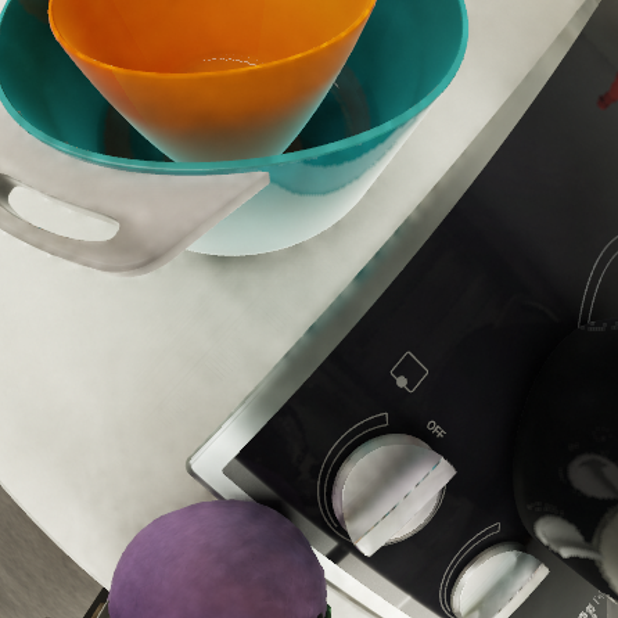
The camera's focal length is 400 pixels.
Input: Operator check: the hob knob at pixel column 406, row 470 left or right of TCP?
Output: Right
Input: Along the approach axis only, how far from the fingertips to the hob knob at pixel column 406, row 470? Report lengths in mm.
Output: Roughly 5 mm
